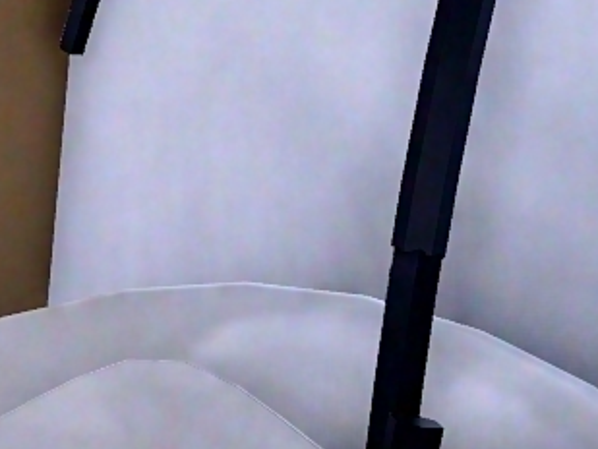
Looking at the surface at <589, 202> and the surface at <333, 22>, the one further back is the surface at <333, 22>.
Looking at the surface at <384, 22> and the surface at <403, 215>, the one further back is the surface at <384, 22>.
Looking at the surface at <299, 409> and the surface at <418, 0>, the one further back is the surface at <418, 0>.
The surface at <589, 295> has a depth from the camera of 15.3cm.
Measured point to point, the surface at <333, 22> and the surface at <403, 215> are 6.5cm apart.
Taking depth into account, the surface at <299, 409> and the surface at <589, 295> are 4.7cm apart.
